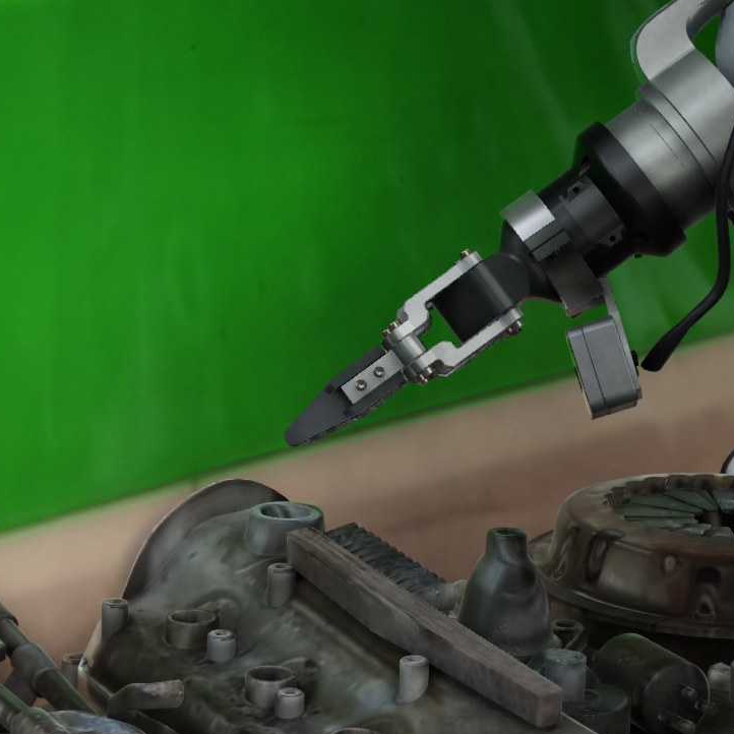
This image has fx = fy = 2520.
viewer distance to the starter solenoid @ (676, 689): 1.25 m
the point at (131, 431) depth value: 1.32 m
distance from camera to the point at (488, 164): 1.46 m
